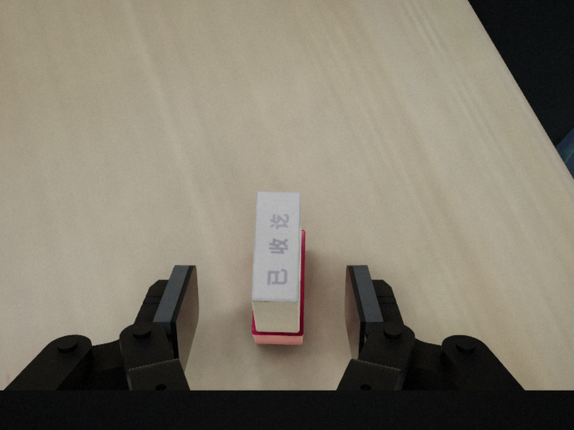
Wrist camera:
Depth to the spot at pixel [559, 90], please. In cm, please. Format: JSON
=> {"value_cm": 43.1}
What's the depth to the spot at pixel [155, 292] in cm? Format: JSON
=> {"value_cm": 19.3}
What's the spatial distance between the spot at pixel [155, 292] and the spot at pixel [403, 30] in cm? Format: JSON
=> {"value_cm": 16.6}
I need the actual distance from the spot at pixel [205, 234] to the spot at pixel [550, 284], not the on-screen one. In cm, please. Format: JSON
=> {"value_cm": 13.6}
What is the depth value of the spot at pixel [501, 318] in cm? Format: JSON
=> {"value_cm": 23.1}
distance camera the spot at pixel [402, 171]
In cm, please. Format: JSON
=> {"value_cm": 25.2}
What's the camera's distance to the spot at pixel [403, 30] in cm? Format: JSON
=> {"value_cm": 27.6}
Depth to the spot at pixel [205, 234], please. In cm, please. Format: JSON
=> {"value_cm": 24.3}
